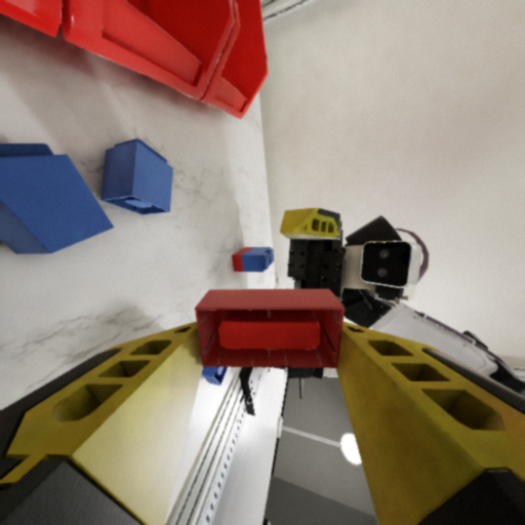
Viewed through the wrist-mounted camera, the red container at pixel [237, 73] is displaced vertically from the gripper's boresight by 21cm up.
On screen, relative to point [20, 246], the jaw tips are lower.
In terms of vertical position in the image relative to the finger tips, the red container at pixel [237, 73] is further up.
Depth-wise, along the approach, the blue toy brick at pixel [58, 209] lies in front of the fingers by 1cm.
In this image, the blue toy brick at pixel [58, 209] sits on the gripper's left.
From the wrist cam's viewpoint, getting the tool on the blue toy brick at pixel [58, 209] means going up.
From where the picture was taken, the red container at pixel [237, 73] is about 25cm away.
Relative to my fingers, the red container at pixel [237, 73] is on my left.
